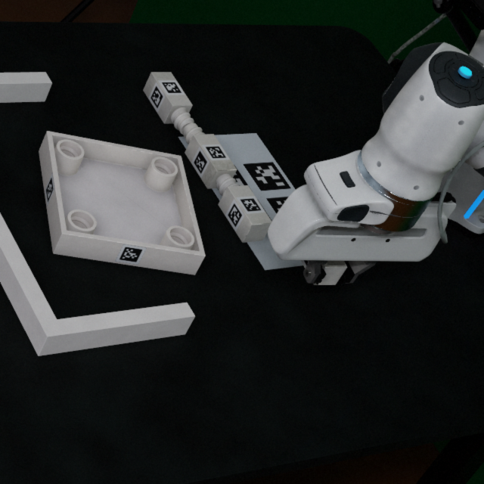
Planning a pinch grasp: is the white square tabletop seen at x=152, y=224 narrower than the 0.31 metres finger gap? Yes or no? yes
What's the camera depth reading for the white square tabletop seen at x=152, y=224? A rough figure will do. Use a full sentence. The distance from the camera to the white square tabletop seen at x=152, y=224 comes out to 1.6 metres.
